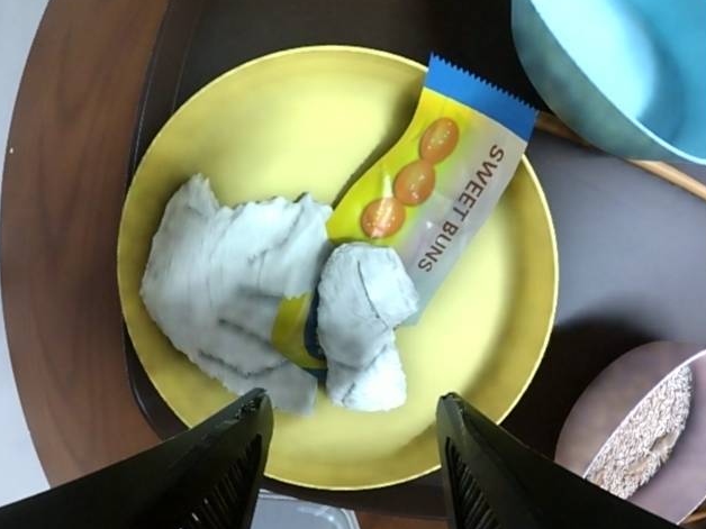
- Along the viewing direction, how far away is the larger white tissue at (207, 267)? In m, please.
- 0.133 m
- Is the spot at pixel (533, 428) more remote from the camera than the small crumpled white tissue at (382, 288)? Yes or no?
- yes
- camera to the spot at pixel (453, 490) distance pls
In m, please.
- 0.068 m
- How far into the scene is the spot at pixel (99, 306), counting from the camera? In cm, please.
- 17.1 cm
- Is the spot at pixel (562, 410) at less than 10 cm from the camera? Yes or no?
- no
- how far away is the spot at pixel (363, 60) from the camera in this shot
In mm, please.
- 112 mm
